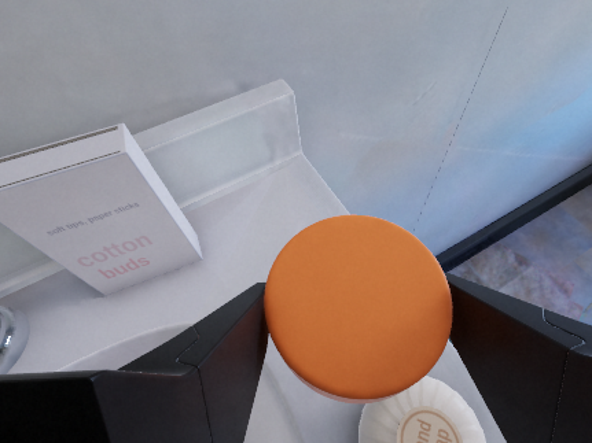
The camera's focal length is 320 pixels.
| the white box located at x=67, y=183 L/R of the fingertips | left |
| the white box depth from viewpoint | 15.5 cm |
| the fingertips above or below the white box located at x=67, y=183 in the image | below |
